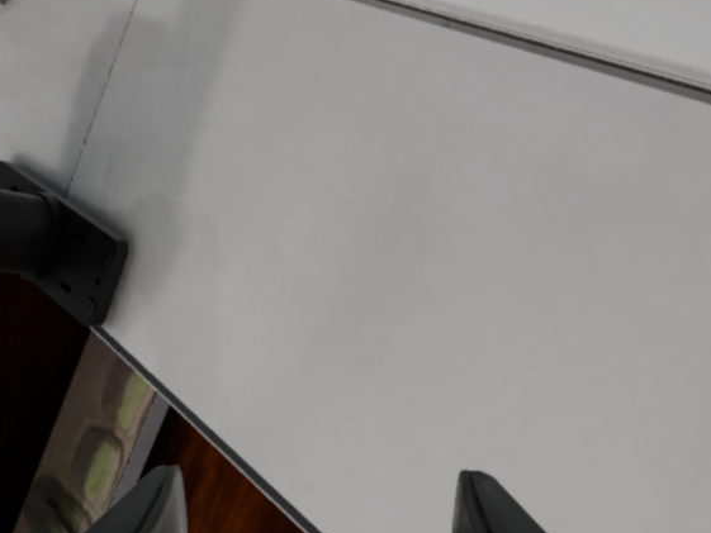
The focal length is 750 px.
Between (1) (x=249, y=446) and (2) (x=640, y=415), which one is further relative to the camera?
(1) (x=249, y=446)

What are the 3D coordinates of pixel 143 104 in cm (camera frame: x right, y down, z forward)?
(-15.6, -11.9, 54.8)

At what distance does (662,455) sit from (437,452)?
0.106m

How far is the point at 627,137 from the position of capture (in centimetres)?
33.9

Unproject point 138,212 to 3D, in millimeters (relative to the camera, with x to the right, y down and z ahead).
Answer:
(-157, -39, 538)

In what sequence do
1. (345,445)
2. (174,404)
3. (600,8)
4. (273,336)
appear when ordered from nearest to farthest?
(600,8) < (345,445) < (273,336) < (174,404)

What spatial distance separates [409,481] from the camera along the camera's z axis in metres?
0.386

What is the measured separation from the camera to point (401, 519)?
386mm

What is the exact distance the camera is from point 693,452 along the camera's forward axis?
1.019 feet

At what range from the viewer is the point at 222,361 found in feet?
1.553

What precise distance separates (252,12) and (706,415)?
35.6 centimetres

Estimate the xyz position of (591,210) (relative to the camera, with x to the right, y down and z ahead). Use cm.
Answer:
(10.6, -2.5, 34.5)

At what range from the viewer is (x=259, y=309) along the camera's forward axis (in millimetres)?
459

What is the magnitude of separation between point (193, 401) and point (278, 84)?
210 mm

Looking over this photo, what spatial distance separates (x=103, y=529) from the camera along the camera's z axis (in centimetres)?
7.6

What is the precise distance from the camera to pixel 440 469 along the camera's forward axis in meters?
0.376

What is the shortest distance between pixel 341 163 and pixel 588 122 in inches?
5.58

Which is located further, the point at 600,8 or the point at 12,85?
the point at 12,85

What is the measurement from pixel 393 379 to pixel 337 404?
0.130 feet

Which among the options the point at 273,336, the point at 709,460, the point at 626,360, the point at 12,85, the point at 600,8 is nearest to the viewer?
the point at 600,8

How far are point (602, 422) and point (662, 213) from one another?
9.4 centimetres

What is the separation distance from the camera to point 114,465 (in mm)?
1867
